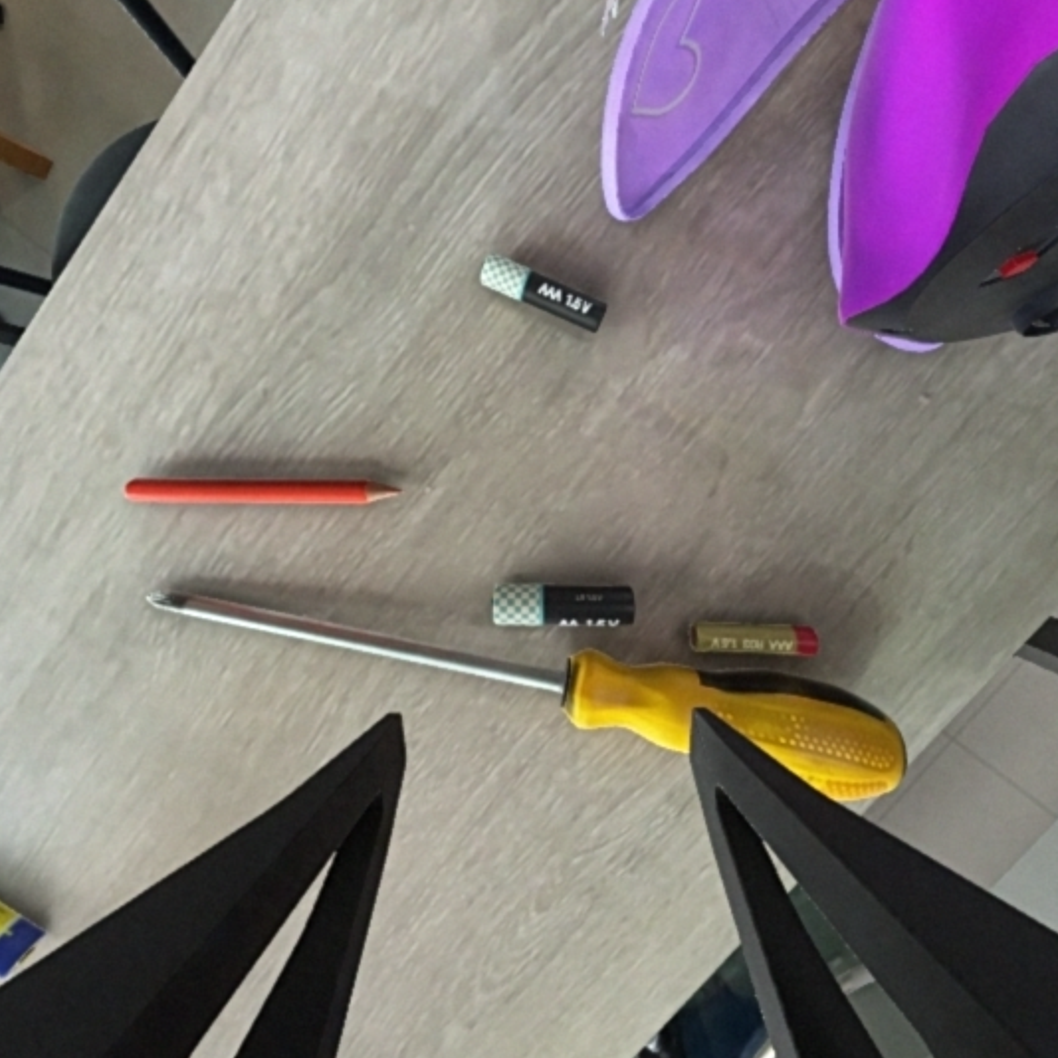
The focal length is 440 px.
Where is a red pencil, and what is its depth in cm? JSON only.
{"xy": [331, 494], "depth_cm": 15.5}
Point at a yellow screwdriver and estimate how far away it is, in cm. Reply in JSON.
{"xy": [843, 736], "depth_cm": 13.5}
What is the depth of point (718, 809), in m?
0.09
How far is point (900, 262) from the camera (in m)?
0.10
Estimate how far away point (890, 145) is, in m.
0.10
